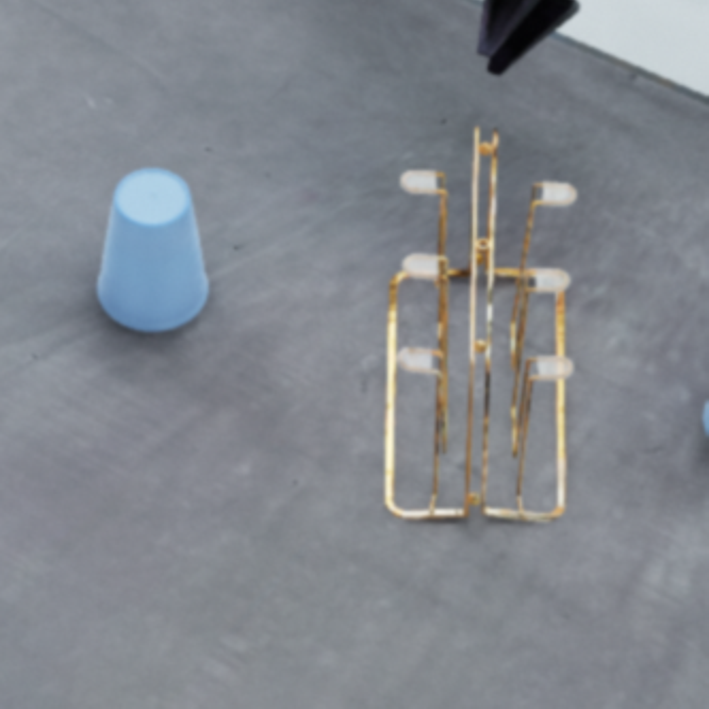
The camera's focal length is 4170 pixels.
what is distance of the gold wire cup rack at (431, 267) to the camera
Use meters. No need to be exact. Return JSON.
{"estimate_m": 3.0}
